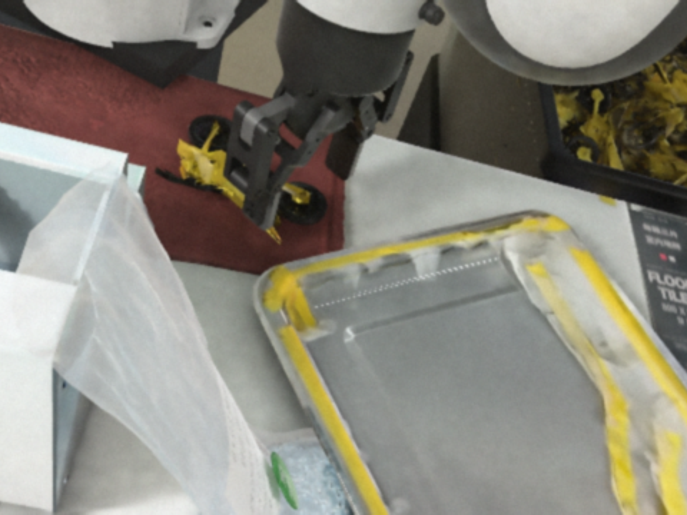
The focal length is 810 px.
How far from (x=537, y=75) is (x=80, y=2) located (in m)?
0.408

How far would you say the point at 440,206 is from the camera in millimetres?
624

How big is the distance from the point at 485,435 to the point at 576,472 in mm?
60

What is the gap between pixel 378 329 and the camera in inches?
20.76

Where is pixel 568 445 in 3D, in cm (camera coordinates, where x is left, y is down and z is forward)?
(-14.2, 11.9, 50.7)

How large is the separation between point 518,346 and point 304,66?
243 mm

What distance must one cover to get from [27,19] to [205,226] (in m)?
0.241

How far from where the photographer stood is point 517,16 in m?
0.284

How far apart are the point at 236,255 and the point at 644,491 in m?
0.299

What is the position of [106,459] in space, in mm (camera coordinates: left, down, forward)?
(125, 107, 430)

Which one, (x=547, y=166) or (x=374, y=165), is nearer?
(x=374, y=165)

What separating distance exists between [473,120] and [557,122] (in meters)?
0.290

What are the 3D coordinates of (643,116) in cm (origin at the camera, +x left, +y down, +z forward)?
(-33.1, -15.5, 88.4)

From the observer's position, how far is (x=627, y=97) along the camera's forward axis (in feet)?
3.095

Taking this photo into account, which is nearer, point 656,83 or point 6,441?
point 6,441

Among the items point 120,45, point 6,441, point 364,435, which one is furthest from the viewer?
point 120,45

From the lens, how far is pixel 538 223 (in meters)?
0.608

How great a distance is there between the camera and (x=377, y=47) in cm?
42.5

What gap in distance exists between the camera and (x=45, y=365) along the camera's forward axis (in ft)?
0.992

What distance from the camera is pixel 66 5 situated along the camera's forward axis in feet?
1.969

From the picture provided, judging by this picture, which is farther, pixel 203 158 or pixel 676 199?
pixel 676 199

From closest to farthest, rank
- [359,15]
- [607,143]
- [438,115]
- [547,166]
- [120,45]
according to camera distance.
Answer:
1. [359,15]
2. [120,45]
3. [547,166]
4. [607,143]
5. [438,115]

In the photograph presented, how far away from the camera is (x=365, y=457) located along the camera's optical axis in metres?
0.467
